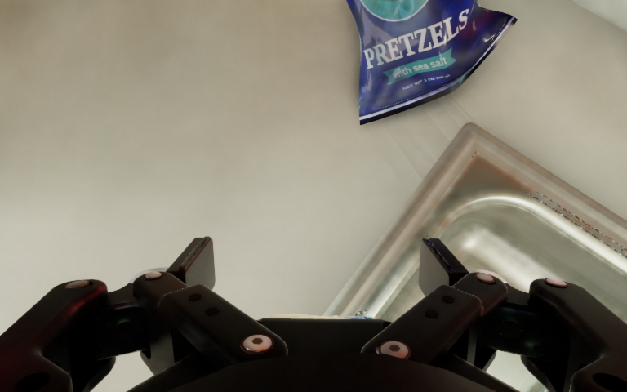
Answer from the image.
### Give me the range from the camera to point (x=154, y=167).
(a) 37 centimeters (b) 21 centimeters
a

### Report the depth value at point (x=390, y=135).
(a) 50 centimeters (b) 34 centimeters (c) 73 centimeters
b

### What is the depth value of point (x=366, y=122)?
(a) 34 centimeters (b) 49 centimeters
a

### What is the depth value of point (x=571, y=196)?
(a) 18 centimeters (b) 31 centimeters
b

### Let me know the depth of point (x=10, y=287).
(a) 24 centimeters (b) 15 centimeters (c) 9 centimeters (d) 38 centimeters
d

